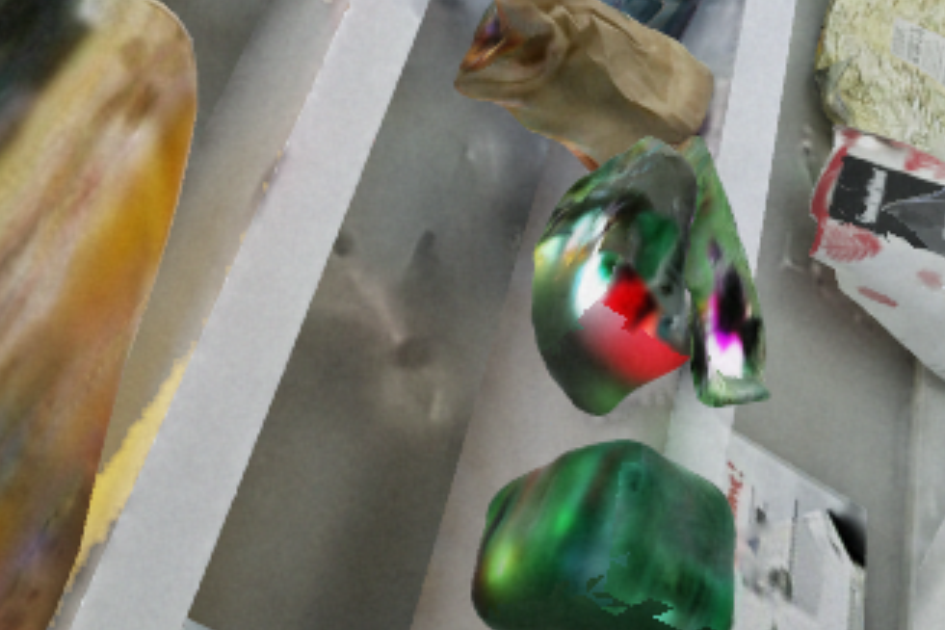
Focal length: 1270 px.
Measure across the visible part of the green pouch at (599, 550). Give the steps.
Real size ≈ 11.2 cm
Endpoints: (480, 546), (733, 555)
Apparent size = sqrt((733 - 480)^2 + (555 - 546)^2) = 253 px
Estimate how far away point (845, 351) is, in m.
1.047
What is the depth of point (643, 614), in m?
0.506
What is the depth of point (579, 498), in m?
0.532
